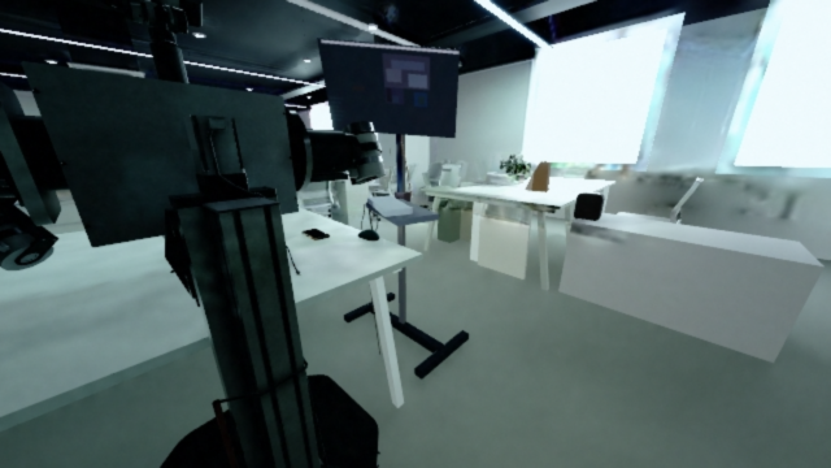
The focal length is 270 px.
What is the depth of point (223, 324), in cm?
46.0
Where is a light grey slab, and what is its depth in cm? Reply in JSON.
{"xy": [387, 203], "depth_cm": 121.7}
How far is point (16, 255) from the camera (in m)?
0.571
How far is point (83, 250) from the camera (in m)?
1.076
